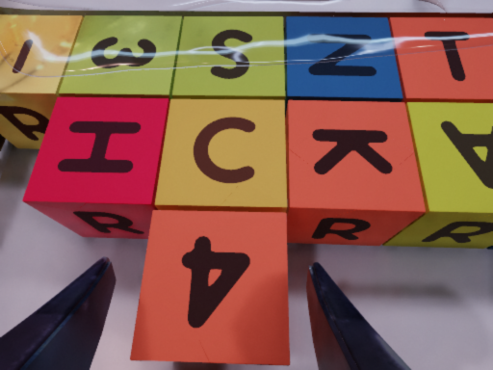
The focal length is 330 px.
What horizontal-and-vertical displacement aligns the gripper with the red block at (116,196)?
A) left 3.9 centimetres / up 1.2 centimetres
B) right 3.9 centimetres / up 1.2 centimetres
A
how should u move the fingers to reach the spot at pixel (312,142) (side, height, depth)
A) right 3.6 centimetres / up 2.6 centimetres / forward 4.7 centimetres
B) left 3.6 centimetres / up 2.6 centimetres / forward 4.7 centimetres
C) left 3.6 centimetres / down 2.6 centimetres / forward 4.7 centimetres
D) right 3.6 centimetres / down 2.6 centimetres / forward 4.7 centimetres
A
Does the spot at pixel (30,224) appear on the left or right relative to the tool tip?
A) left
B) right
A
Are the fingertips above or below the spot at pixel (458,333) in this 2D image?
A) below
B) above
B
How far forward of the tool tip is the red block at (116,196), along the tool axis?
2.8 centimetres.
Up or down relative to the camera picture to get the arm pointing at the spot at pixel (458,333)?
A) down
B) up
A
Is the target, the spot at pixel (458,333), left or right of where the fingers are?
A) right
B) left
A
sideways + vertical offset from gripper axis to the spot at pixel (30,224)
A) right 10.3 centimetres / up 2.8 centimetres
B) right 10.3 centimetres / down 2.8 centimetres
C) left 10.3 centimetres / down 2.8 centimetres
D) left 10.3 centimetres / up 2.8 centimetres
C
